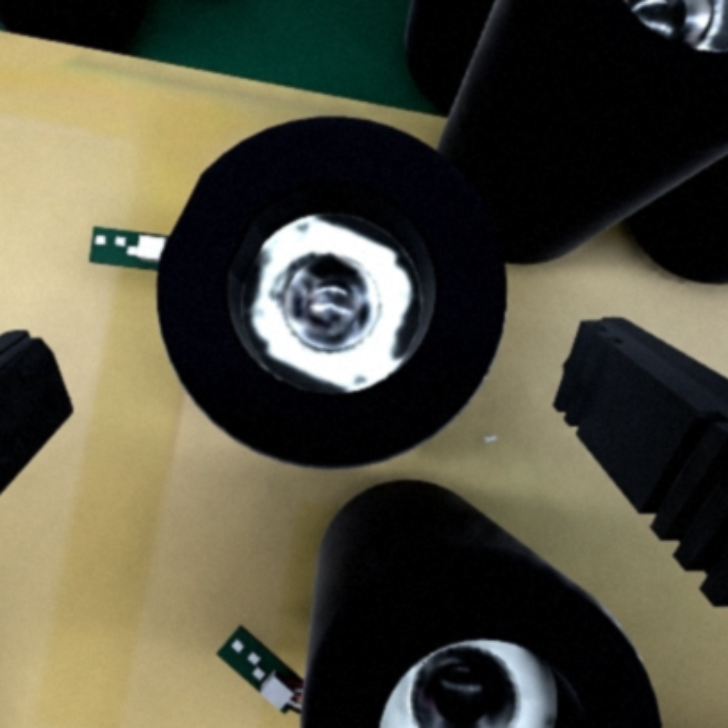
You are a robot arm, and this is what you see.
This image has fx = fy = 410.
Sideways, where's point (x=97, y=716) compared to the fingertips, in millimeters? left: 112
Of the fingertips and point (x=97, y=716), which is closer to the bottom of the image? point (x=97, y=716)
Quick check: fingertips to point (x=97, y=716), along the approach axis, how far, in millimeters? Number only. 23
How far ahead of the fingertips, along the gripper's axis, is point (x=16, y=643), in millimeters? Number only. 44
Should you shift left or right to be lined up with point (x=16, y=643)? left
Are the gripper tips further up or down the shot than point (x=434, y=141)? down
